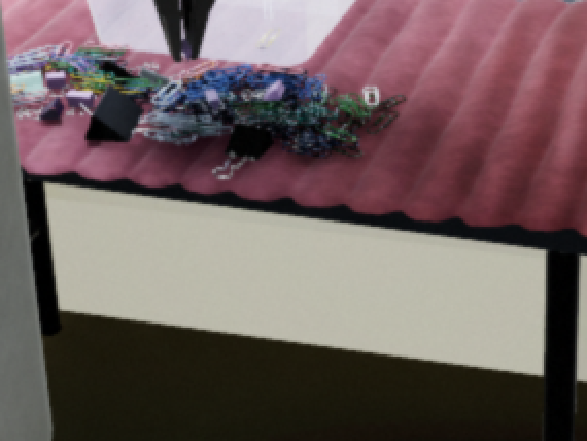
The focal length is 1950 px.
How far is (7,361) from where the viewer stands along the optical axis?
61.0 cm

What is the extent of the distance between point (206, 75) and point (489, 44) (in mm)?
176

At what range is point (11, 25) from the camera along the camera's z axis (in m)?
1.217

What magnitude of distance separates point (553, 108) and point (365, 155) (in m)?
0.118

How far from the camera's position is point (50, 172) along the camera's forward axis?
3.464ft

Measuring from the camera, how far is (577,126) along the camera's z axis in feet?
3.497

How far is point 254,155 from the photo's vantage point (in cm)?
104.7

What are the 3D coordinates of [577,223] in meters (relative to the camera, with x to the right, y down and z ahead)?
(0.144, 0.002, 0.980)

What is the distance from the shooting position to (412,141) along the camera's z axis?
3.476 ft

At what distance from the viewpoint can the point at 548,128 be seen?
107.0 centimetres

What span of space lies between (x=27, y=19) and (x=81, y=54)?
80 mm

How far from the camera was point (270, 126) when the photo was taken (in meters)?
1.067

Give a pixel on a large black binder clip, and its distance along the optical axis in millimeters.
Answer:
[122,114], 1085 millimeters

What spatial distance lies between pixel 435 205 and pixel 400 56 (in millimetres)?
179

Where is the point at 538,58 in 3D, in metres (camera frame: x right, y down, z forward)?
(0.145, -0.096, 1.147)
